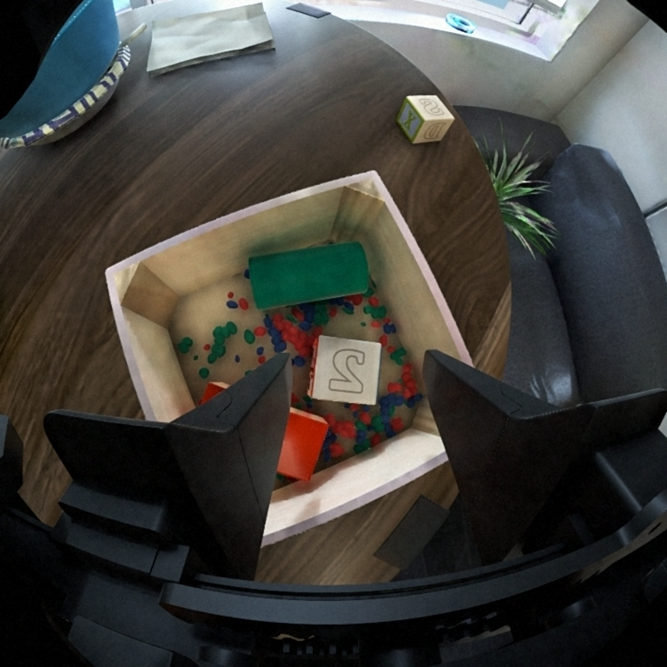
wrist-cam TCP alignment to the loose beads at (386, 427):
Right 2.1cm; down 6.2cm
the green block at (314, 279) left-right relation to gripper:
Left
wrist cam up-down from the gripper's centerline to the white napkin at (165, 52):
Up 23.0cm
